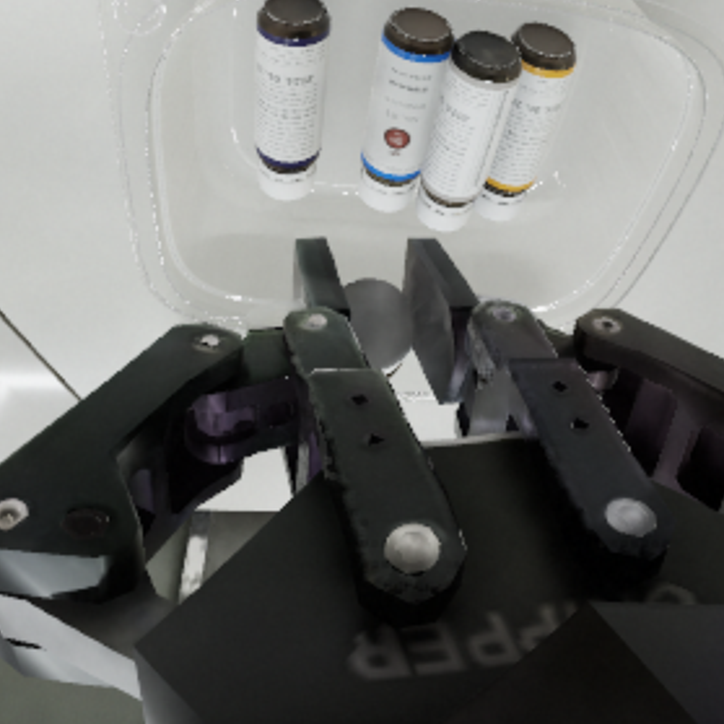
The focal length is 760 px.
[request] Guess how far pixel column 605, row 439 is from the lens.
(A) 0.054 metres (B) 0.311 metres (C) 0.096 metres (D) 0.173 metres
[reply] (C)
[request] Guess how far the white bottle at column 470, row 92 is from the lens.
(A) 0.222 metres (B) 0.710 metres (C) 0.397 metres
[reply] (A)
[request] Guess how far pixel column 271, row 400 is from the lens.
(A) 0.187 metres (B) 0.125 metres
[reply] (B)
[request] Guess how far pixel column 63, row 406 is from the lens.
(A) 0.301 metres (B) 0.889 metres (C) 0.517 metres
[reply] (C)
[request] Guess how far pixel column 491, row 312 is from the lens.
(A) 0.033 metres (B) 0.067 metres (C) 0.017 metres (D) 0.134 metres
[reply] (D)
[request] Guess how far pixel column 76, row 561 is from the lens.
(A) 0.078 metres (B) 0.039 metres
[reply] (A)
